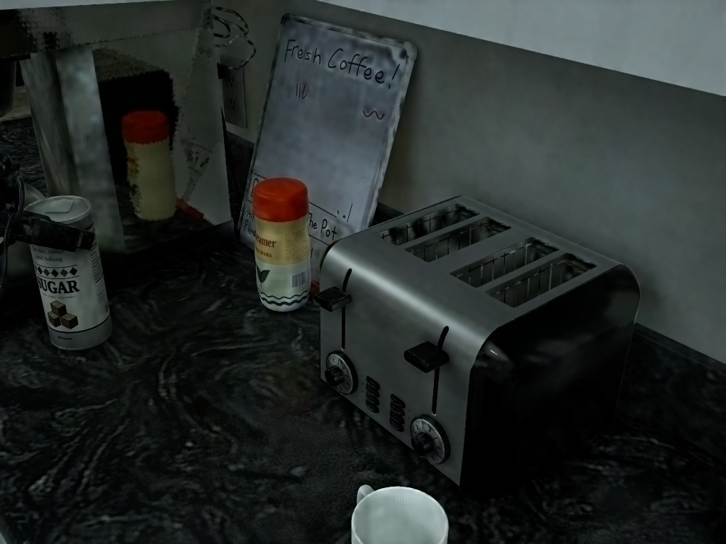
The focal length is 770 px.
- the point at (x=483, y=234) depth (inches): 35
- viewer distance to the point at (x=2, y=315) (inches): 40
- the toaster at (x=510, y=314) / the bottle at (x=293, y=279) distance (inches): 16
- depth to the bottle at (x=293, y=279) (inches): 40
